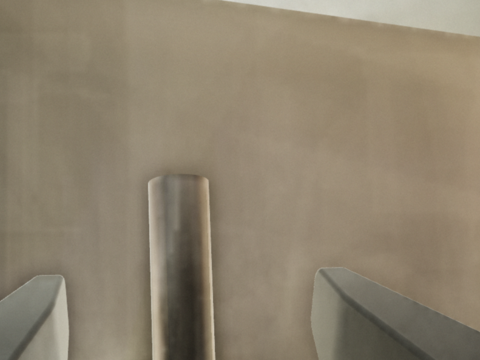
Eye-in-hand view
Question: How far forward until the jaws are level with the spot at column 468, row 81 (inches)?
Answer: 2.9 inches

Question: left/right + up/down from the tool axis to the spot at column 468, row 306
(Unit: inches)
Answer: Right 2.6 inches and down 1.0 inches

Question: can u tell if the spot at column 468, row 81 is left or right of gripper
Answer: Right

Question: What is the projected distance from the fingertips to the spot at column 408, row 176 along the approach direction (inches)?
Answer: 2.2 inches

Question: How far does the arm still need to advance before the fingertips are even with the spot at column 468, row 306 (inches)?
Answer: 1.6 inches

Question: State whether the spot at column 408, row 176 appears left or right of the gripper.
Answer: Right

